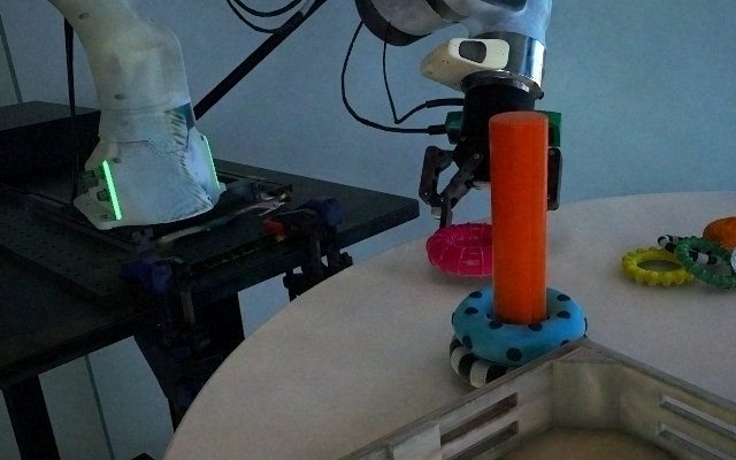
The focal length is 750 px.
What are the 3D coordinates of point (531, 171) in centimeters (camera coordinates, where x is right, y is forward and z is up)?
(10.9, 49.6, 3.9)

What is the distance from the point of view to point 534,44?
78.1 centimetres

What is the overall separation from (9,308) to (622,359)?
0.645m

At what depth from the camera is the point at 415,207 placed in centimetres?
103.9

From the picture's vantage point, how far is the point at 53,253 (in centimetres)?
93.1

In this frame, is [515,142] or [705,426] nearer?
[705,426]

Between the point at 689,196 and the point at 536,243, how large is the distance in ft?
1.532

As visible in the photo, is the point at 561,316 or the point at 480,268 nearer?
the point at 561,316

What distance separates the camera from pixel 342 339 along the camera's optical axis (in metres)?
0.637

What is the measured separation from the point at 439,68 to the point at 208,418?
1.410ft

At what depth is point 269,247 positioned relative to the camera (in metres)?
0.919

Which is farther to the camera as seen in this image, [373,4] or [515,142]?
[373,4]

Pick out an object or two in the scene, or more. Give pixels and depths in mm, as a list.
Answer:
- ring holder (513, 275): 524 mm
- yellow green ring (635, 258): 715 mm
- pink ring (473, 259): 698 mm

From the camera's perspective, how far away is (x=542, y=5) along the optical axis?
797 mm

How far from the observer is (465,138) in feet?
2.611

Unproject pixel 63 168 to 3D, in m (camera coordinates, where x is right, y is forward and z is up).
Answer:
(-0.589, 1.448, 0.119)

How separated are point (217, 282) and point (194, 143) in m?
0.222

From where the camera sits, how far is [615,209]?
87.4 cm
